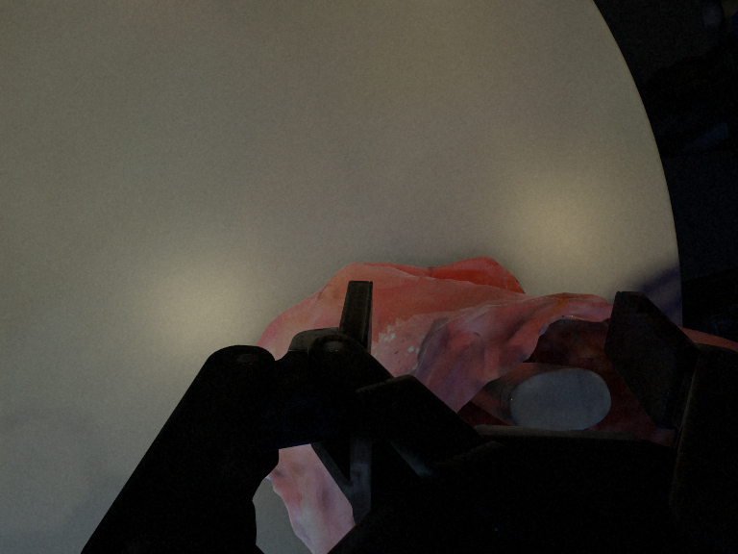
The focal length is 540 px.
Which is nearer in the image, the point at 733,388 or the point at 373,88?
the point at 733,388

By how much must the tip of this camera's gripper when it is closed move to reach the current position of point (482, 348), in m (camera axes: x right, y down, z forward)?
(0.006, 0.018, 0.031)

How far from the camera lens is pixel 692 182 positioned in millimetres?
1269

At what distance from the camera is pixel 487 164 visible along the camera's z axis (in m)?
0.385

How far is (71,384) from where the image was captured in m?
0.364

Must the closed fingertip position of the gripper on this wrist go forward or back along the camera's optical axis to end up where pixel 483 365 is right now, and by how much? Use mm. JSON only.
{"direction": "forward", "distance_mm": 26}

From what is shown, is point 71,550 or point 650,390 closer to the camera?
point 650,390

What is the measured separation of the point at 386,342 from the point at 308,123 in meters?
0.207

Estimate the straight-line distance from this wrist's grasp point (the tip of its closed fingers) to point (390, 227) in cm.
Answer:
21.3

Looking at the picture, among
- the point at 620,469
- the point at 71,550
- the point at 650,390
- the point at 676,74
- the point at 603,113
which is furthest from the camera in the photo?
the point at 676,74

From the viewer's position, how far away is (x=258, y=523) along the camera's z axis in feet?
1.158

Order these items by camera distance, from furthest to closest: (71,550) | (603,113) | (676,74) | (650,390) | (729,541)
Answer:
1. (676,74)
2. (603,113)
3. (71,550)
4. (650,390)
5. (729,541)

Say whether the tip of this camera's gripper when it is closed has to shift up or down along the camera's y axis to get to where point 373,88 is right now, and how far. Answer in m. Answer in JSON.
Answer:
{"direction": "up", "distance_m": 0.145}

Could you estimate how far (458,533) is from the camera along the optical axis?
0.251 ft

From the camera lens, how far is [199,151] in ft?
1.262

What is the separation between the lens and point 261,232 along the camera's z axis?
0.378 m

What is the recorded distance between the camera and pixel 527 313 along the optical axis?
0.709 ft

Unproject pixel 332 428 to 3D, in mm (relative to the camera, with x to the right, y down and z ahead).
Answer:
(-8, 33, 119)

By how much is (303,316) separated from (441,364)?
119mm

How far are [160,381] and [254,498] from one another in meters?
0.099

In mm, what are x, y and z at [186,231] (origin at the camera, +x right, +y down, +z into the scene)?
(-127, -32, 377)

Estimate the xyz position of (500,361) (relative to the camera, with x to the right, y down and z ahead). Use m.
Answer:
(0.048, 0.031, 0.199)

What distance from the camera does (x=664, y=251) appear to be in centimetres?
37.8

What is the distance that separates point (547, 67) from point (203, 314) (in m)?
0.302

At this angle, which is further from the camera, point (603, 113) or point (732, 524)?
point (603, 113)

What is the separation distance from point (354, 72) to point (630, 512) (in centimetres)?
36.5

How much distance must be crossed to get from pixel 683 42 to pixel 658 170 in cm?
151.4
